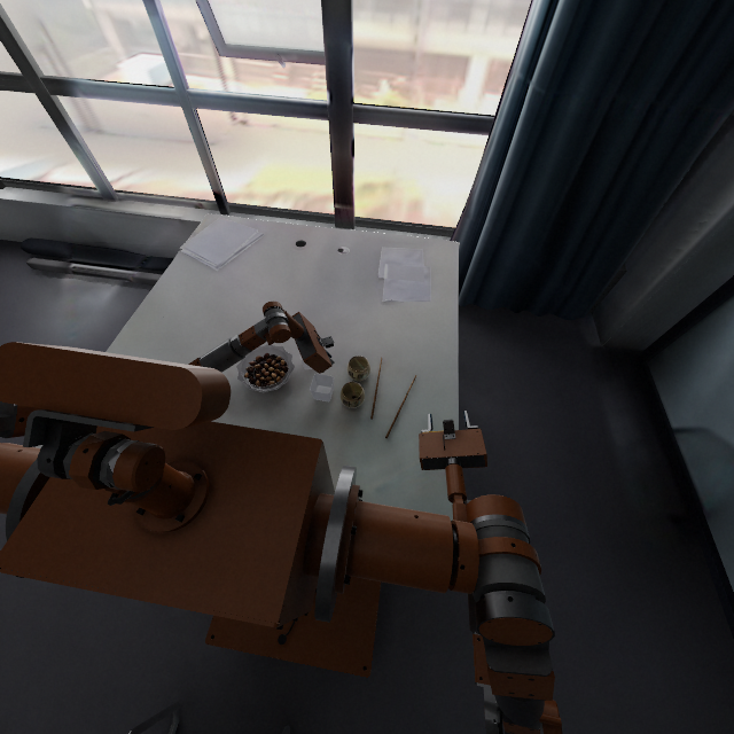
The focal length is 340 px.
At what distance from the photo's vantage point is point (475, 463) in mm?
803

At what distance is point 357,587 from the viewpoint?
1.211m

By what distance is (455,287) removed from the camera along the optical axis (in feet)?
4.519

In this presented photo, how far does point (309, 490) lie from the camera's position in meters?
0.347

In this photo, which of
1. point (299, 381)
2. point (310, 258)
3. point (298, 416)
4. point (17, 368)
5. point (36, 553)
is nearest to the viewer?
point (17, 368)

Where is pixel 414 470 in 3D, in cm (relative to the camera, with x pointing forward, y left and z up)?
(95.7, -13.6, -29.6)

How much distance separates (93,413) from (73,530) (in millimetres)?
185

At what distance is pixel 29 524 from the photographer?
0.323 meters

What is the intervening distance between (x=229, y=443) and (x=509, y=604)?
1.087 feet

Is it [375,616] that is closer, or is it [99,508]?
[99,508]

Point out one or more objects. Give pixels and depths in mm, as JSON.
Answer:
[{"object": "clear bowl", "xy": [265, 350], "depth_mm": 1131}, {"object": "loose sheet", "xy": [411, 291], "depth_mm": 1356}, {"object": "white sheets", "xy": [210, 249], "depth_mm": 1467}]

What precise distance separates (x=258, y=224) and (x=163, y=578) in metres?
1.581

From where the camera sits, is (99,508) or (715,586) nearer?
(99,508)

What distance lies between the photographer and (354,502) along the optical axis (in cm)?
38.0

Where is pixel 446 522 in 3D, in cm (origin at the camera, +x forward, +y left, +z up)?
(39.1, -9.3, -18.1)

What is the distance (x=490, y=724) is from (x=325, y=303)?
1.185 meters

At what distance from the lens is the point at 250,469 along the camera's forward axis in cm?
35.7

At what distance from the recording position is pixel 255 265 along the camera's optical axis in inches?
56.03
